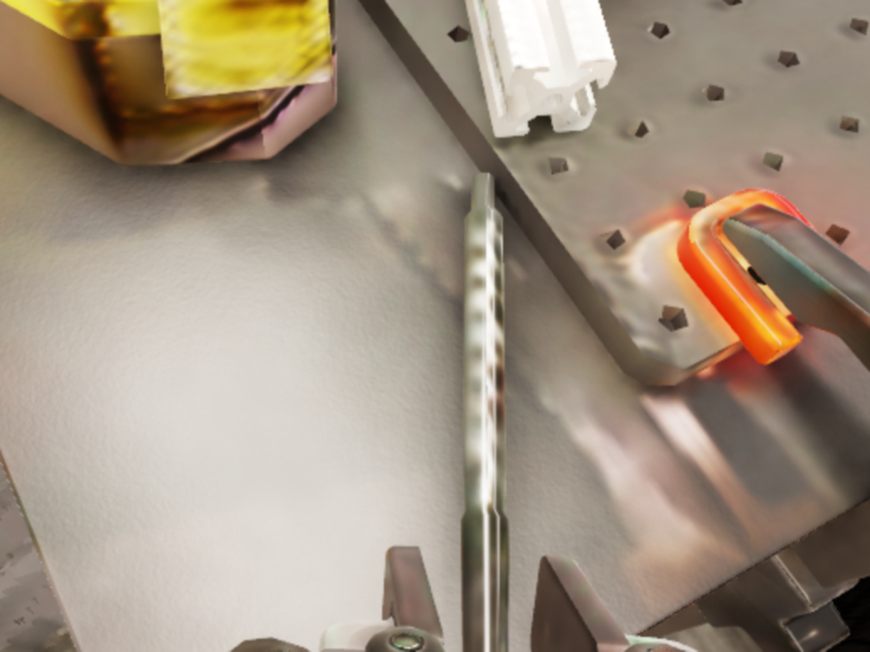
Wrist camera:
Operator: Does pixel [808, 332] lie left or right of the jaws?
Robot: right
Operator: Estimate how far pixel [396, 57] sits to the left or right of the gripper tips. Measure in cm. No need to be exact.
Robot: left by 1 centimetre
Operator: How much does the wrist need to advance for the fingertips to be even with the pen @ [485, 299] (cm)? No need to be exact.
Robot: 5 centimetres
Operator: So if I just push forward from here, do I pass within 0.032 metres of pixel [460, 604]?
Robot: yes
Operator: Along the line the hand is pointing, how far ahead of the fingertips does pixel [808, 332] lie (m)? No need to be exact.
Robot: 0.06 metres
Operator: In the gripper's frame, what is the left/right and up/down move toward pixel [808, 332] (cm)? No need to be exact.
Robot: right by 9 centimetres, up by 4 centimetres
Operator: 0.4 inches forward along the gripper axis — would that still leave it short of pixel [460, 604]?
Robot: yes
